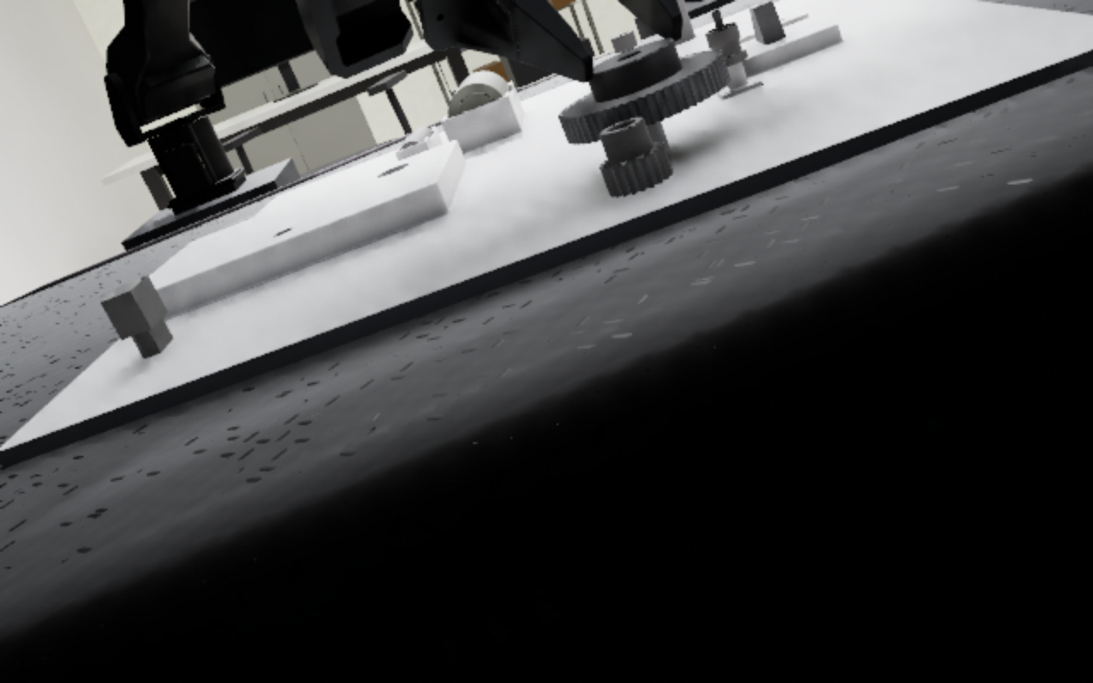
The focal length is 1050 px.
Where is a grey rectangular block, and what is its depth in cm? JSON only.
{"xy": [130, 299], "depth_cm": 38.2}
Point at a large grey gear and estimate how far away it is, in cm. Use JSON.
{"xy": [642, 77], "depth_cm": 36.2}
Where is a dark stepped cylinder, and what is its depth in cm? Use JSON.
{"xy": [733, 48], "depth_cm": 43.0}
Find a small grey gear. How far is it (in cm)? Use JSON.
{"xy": [624, 156], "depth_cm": 34.3}
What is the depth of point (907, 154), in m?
0.29
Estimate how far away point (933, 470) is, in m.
0.24
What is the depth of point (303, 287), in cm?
40.4
